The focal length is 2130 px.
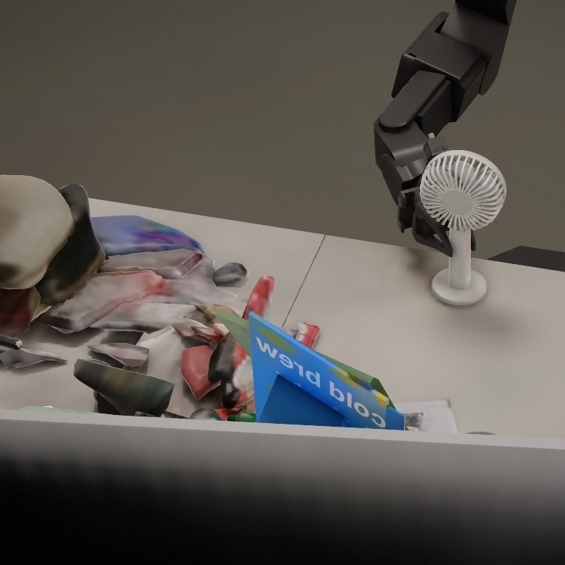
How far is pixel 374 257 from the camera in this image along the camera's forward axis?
2862 mm

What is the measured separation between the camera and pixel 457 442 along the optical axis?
2.19 m

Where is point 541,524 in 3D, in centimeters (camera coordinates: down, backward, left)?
(25.4, -223.0, -27.1)

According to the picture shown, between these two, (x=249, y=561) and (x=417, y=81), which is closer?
(x=249, y=561)

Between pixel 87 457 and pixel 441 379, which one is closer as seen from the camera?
pixel 87 457

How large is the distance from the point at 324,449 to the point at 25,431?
33.9cm

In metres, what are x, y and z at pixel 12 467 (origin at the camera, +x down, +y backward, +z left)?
(0.207, -2.376, 0.301)

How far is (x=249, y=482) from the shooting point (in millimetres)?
2298

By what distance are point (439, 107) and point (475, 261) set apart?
0.24 meters

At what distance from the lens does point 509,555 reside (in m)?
2.27

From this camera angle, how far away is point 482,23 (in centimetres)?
305.4

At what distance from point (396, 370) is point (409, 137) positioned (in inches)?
14.06

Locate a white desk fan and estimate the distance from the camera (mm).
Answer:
(453,285), 2788 mm

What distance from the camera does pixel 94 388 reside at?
259.9cm

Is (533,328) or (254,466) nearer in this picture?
(254,466)

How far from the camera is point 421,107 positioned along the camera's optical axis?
2.92 metres

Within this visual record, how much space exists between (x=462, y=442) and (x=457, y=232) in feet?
1.94

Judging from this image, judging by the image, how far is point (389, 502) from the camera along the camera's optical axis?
2.26 meters
